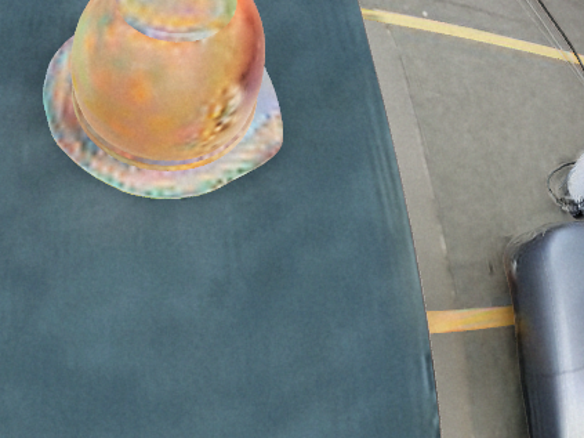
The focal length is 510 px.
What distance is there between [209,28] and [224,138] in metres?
0.04

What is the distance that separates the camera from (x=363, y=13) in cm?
128.4

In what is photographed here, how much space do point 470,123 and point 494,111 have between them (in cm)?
11.3

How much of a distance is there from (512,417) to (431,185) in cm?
55.9

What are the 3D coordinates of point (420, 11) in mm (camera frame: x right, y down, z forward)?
(384, -585, 1355)

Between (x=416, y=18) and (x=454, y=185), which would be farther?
(x=416, y=18)

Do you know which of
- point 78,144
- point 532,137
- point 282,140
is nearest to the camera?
point 78,144

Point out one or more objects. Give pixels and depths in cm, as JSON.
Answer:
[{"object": "orange dome shaped jelly cup", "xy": [195, 55], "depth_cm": 14.0}]

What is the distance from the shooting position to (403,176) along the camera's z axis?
3.703ft

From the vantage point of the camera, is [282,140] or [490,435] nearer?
[282,140]

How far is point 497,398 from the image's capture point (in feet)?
3.30

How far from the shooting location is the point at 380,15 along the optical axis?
1298 millimetres

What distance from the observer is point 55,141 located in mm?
170

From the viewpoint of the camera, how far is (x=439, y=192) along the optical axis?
44.94 inches

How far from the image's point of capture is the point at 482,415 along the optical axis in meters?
0.98

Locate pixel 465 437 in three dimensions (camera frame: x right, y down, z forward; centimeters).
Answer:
(36.7, 45.5, 95.7)

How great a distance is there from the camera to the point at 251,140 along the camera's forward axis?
0.19m

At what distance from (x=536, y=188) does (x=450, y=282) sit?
402 millimetres
